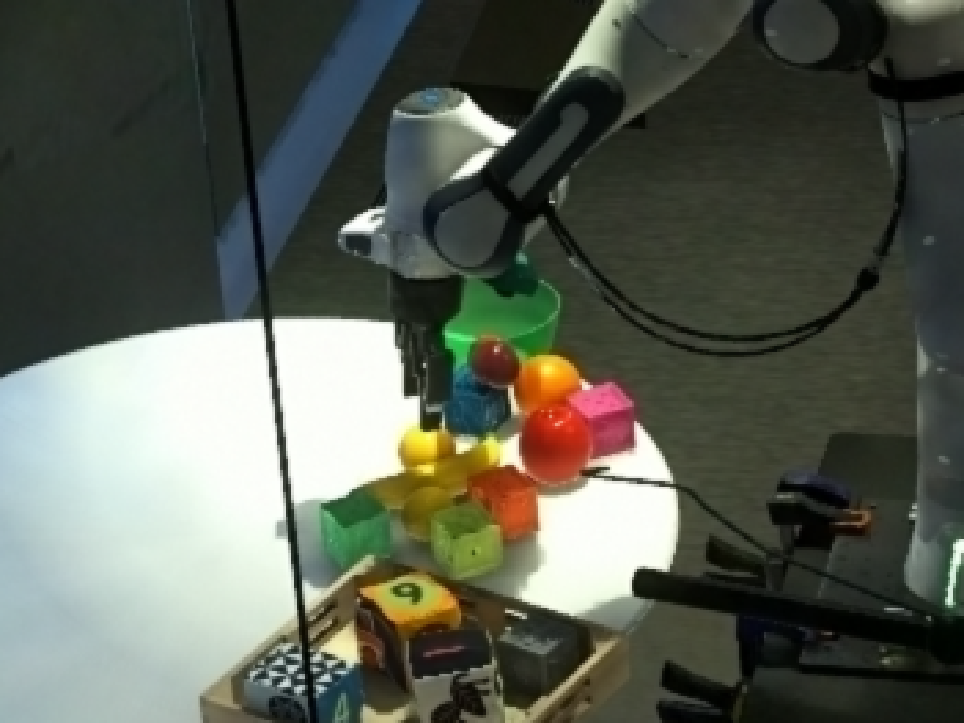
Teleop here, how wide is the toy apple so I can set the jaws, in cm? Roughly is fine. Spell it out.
Seven centimetres.
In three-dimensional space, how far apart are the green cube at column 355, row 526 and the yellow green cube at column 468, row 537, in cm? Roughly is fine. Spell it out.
Twelve centimetres.
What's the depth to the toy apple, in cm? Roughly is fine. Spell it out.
Three hundred ninety centimetres.
